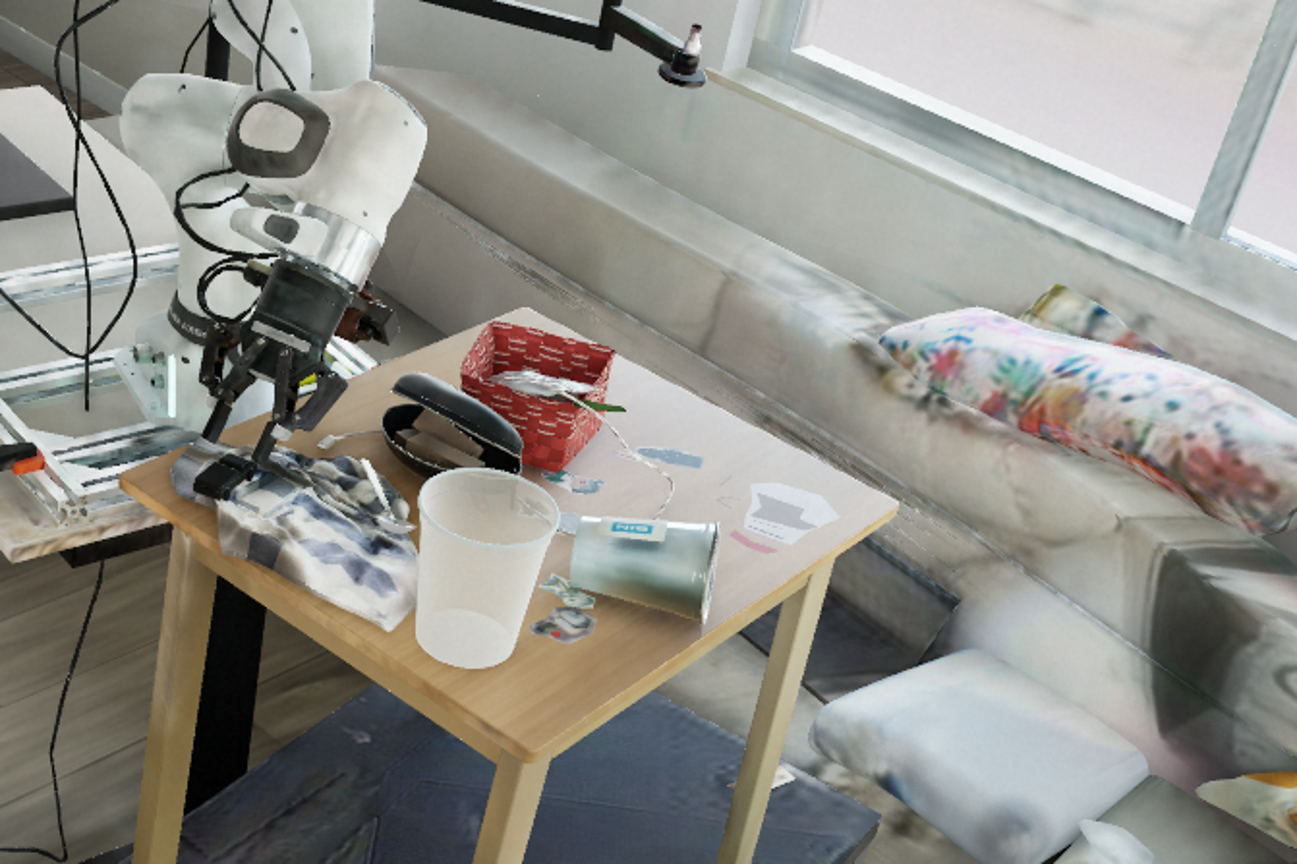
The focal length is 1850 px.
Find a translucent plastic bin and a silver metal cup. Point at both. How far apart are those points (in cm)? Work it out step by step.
Translucent plastic bin: at (482, 540), depth ≈ 157.7 cm
Silver metal cup: at (634, 569), depth ≈ 160.9 cm
Gap in the image plane ≈ 13.5 cm
Depth gap = 160.9 − 157.7 = 3.2 cm
Distance = √(gap in the image plane² + depth gap²) = √(13.5² + 3.2²) = 13.9 cm
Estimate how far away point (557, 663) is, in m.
1.566
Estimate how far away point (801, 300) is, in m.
2.950
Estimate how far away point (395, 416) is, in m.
1.828
